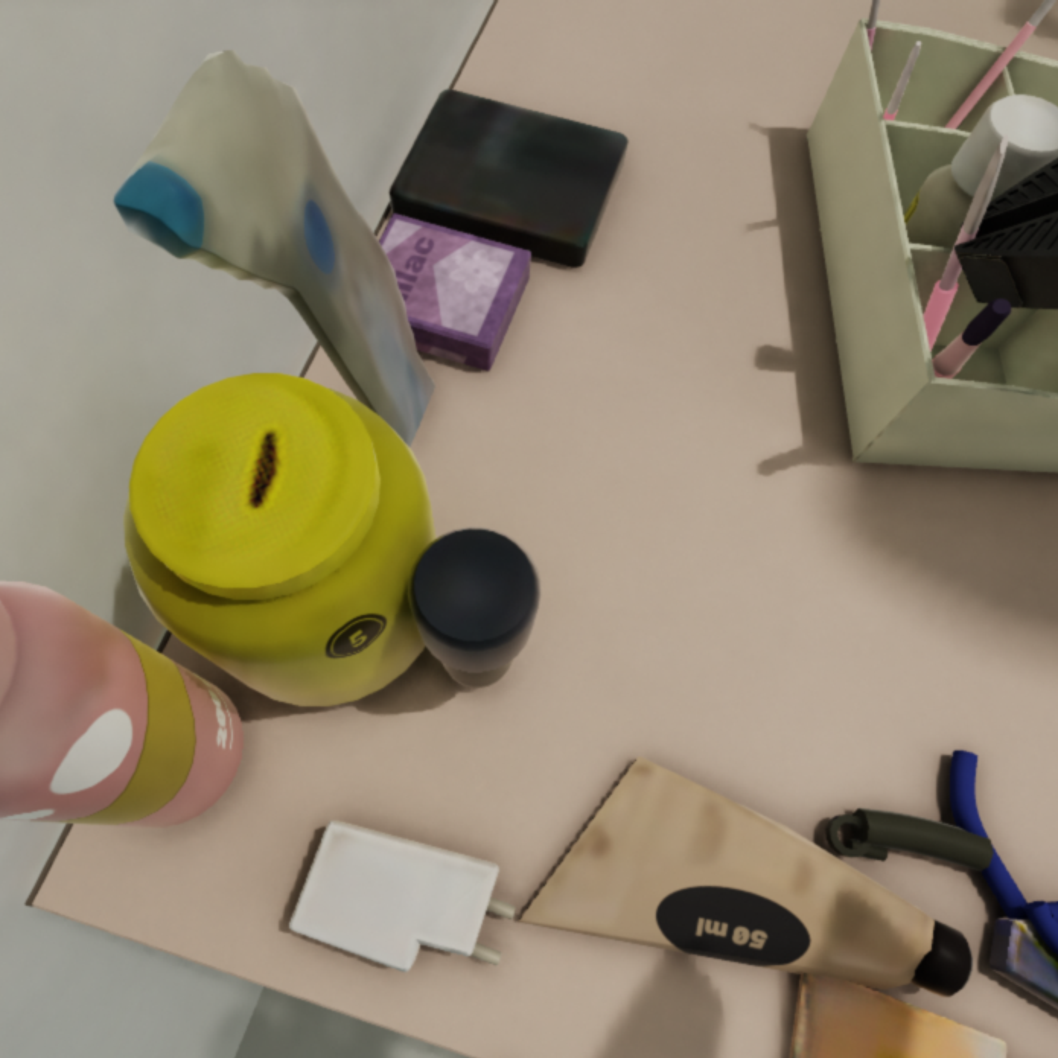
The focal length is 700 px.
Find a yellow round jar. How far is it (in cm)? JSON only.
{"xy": [318, 611], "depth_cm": 21.3}
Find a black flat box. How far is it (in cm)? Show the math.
Location: (542, 200)
Opposite edges: (412, 144), (607, 204)
Size in pixels = √((607 − 412)² + (204 − 144)²) = 204 px
Real size ≈ 11.3 cm
Distance from the camera = focal length × real size ÷ size in pixels = 700 × 11.3 ÷ 204 = 38.8 cm
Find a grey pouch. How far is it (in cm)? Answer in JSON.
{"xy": [206, 163], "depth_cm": 18.3}
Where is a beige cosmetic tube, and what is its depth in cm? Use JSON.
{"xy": [707, 892], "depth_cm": 25.7}
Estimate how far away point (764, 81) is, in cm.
43.3
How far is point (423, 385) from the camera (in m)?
0.334
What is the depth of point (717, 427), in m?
0.346
